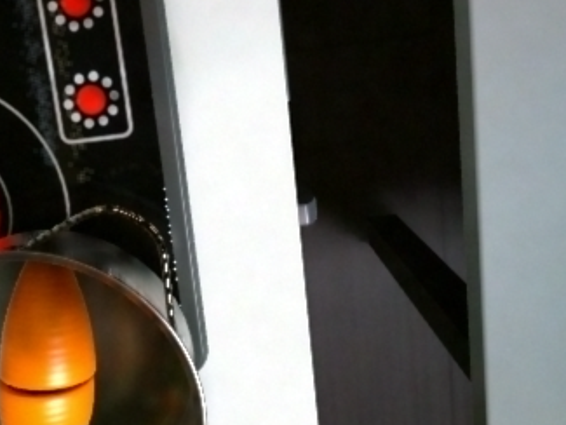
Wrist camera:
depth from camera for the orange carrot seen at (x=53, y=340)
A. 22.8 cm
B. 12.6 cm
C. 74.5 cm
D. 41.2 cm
A
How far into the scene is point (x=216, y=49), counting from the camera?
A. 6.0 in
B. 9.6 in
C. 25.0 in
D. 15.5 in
B
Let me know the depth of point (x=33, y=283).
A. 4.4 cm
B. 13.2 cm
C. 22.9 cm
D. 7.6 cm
C
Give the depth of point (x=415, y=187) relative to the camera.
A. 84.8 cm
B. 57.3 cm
A
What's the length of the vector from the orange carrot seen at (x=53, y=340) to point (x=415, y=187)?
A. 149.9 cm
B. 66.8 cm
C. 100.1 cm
B
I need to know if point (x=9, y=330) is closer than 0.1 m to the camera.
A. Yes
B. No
B
